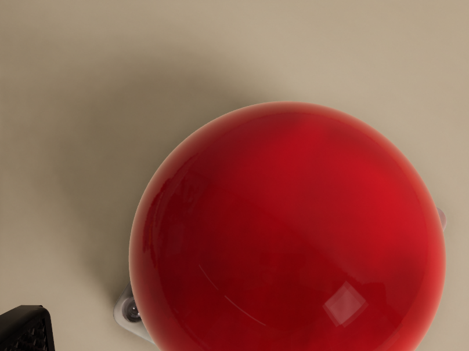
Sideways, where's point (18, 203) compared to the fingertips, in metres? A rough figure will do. 0.10 metres left
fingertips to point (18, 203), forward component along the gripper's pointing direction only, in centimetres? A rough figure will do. 10 centimetres
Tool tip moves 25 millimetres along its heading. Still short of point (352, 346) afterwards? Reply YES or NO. NO
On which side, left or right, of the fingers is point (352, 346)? right
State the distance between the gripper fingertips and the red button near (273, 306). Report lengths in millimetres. 13 millimetres
